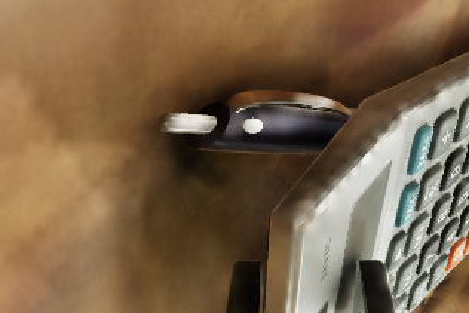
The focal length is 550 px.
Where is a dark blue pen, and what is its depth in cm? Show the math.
Location: (276, 131)
Endpoints: (257, 90), (257, 152)
Apparent size = 152 - 90 = 62 px
Actual size: about 1.5 cm
Depth = focal length * actual size / apparent size = 550 * 1.5 / 62 = 13.3 cm
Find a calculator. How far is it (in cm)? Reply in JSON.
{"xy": [399, 150], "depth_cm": 13.6}
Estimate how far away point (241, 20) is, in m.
0.119
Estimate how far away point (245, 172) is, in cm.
15.4
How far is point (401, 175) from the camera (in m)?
0.144
